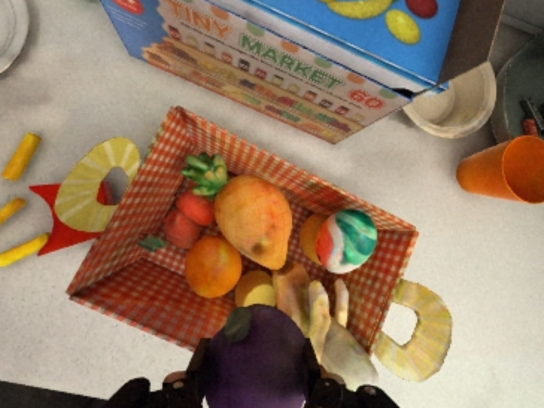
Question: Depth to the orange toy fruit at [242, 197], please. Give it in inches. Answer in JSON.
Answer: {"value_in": 9.9}

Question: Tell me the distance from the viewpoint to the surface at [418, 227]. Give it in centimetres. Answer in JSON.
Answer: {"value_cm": 38.7}

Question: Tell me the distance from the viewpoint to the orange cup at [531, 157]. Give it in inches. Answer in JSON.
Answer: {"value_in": 13.9}

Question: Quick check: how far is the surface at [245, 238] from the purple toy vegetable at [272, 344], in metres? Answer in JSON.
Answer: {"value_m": 0.106}

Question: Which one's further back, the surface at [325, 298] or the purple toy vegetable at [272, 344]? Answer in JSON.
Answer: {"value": "surface at [325, 298]"}

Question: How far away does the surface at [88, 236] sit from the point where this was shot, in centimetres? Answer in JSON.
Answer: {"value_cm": 28.5}

